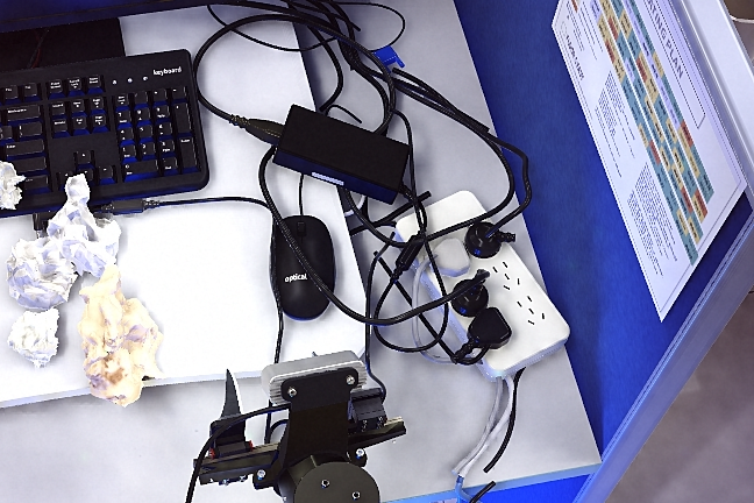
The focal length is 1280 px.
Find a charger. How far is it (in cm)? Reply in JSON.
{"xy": [303, 142], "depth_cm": 125.9}
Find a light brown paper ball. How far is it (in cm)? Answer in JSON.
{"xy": [125, 360], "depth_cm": 114.2}
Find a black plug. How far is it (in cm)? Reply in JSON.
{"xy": [490, 321], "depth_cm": 120.4}
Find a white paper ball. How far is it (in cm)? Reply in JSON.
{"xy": [70, 236], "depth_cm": 116.7}
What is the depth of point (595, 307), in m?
1.15
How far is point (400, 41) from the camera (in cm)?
143.6
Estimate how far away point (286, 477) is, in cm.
96.5
